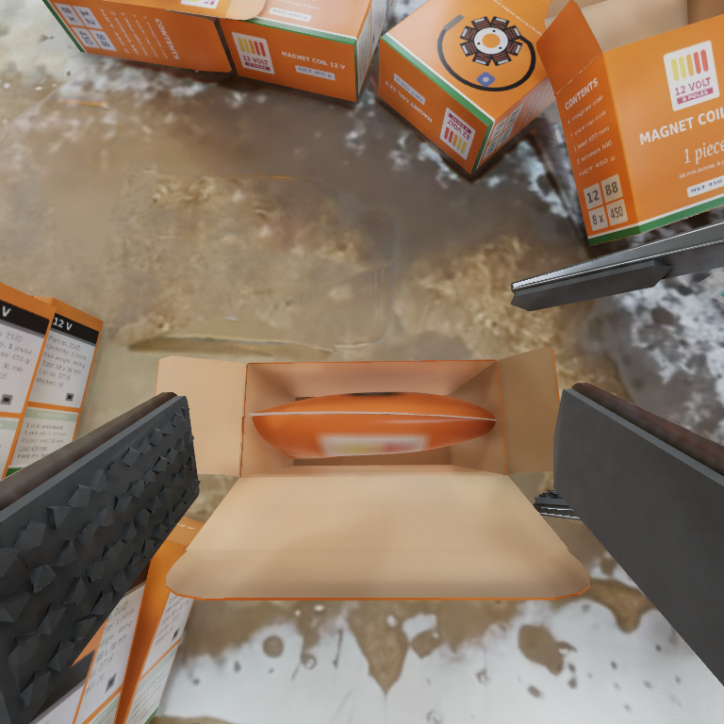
The orange packet @ (x=393, y=418) sits 16.3 cm from the camera.
The distance from the camera to the spot at pixel (x=61, y=19) comes out to 30.7 cm.
The spot at pixel (x=324, y=388) lies at roughly 22.9 cm from the camera.
Of the spot at pixel (x=572, y=294) and the spot at pixel (x=372, y=24), the one in front from the camera's view is the spot at pixel (x=572, y=294).
Straight-line distance, the spot at pixel (x=572, y=294) to the orange packet @ (x=393, y=418): 9.3 cm.
